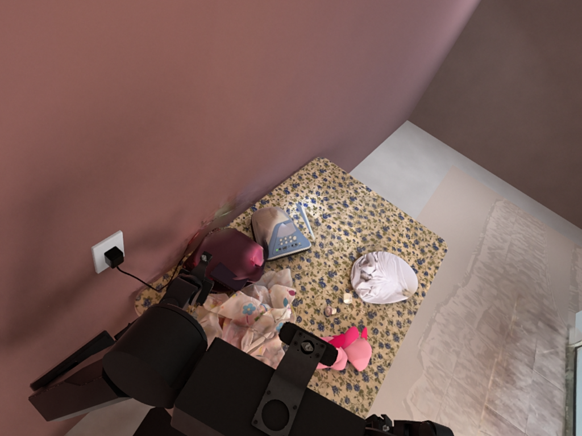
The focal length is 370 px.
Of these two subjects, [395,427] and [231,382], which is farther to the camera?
[395,427]

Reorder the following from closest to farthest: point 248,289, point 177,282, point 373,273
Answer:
point 177,282, point 248,289, point 373,273

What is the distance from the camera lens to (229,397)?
20.04 inches

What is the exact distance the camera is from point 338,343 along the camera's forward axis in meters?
1.19

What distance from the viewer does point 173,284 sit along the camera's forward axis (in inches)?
36.19

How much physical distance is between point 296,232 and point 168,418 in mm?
862

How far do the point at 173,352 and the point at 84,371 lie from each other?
0.712 feet

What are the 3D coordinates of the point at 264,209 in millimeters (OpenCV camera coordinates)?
(-104, -32, 1432)

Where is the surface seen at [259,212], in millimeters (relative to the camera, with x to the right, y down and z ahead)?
(-124, -21, 1440)

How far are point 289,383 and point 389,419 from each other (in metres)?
0.62

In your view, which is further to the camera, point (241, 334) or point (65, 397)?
point (241, 334)

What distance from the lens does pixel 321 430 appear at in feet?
1.69

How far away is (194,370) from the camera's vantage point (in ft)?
1.70

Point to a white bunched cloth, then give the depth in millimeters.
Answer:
[368, 277], 1458 millimeters

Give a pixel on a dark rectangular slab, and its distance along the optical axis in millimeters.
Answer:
(223,273), 1199 millimeters

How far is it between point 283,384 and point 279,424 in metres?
0.05

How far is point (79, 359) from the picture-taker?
29.96 inches

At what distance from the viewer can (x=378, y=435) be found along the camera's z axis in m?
0.55

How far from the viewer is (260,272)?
1237 millimetres
